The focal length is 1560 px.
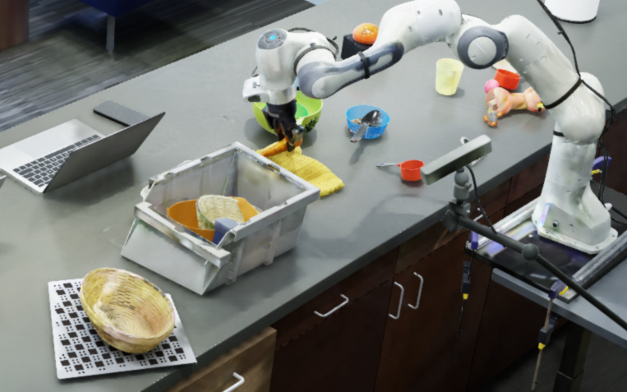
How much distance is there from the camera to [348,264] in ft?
11.910

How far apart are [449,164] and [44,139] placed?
1.168m

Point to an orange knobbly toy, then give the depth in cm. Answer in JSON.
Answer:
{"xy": [501, 103], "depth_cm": 431.2}

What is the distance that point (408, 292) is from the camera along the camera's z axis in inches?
156.66

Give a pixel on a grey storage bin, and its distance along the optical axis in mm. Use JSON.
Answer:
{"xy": [279, 194], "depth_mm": 3641}

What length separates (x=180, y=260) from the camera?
3.454 m

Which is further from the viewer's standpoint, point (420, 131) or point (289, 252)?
point (420, 131)

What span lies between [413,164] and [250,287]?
699mm

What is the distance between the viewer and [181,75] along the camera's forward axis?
14.171 feet

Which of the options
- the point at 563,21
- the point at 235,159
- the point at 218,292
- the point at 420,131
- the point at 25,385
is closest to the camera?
the point at 25,385

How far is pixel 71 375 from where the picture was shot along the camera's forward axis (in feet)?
10.340

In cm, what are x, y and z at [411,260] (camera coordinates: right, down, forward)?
(24.6, 16.3, 391.7)

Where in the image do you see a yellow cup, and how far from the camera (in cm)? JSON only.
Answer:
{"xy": [451, 66], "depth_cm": 441.9}

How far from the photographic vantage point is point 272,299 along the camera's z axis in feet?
11.405

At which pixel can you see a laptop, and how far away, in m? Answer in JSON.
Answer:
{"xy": [62, 143], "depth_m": 3.916}

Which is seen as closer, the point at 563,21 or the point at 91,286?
the point at 91,286

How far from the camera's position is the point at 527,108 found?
4.363 metres

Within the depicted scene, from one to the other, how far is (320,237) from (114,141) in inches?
21.38

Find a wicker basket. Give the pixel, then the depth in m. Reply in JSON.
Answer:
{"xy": [121, 303], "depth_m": 3.350}

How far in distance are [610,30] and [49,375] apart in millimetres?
2439

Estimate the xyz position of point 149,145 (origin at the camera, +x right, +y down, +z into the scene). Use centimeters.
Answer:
(-42.0, -13.0, 398.1)

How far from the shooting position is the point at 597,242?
390.3 centimetres
